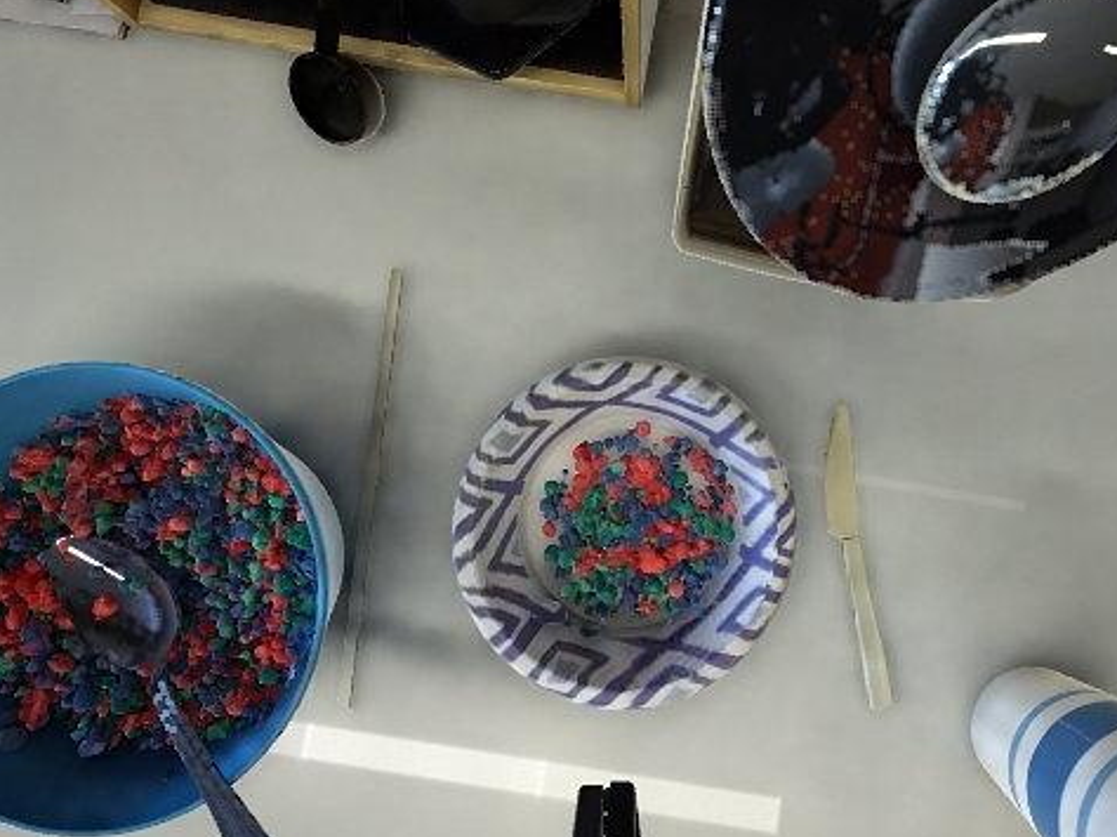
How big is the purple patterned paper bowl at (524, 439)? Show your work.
True size ≈ 14.8 cm
Opposite edges: (624, 356), (624, 709)
Size in the image = 709 - 356 = 353 px
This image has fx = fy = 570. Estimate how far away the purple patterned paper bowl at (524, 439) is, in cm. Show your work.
Depth = focal length × true size / size in the image = 570 × 14.8 / 353 = 23.9 cm
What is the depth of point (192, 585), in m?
0.251
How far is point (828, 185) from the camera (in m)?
0.146
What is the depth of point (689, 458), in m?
0.271
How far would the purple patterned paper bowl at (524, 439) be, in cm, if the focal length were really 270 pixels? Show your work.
Depth = focal length × true size / size in the image = 270 × 14.8 / 353 = 11.3 cm
